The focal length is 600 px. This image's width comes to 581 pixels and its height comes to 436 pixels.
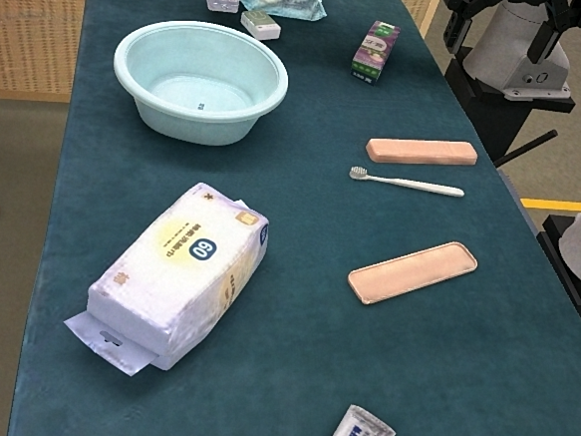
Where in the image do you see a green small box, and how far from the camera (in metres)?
(253, 18), 1.157 metres

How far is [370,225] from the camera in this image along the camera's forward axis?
33.56 inches

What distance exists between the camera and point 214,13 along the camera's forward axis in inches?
46.86

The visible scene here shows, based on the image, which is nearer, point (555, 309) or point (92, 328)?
point (92, 328)

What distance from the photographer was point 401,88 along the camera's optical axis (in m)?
1.137

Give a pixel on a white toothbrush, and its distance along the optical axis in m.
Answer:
(446, 191), 0.933 m

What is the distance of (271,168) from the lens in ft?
2.940

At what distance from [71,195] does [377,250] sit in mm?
415

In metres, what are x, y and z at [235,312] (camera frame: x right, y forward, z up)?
(-0.065, 0.700, -0.112)

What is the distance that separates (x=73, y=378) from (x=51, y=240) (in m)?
0.190

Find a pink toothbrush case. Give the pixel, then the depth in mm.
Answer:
(381, 154), 953 mm

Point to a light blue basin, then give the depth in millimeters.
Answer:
(205,104), 965 millimeters

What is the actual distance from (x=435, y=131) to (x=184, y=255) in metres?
0.594

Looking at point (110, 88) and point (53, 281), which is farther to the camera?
point (110, 88)

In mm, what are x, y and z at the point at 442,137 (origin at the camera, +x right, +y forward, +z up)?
(268, 1050, 142)

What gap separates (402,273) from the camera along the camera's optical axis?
0.798 m

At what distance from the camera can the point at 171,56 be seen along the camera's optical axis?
0.985 meters

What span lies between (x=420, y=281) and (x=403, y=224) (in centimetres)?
10.6

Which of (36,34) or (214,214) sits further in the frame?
(36,34)

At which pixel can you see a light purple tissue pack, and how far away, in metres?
(216, 264), 0.641 metres

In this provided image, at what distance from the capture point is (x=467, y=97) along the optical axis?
3.901 feet

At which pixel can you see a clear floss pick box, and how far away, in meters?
(224, 2), 1.118 meters

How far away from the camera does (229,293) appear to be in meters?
0.663
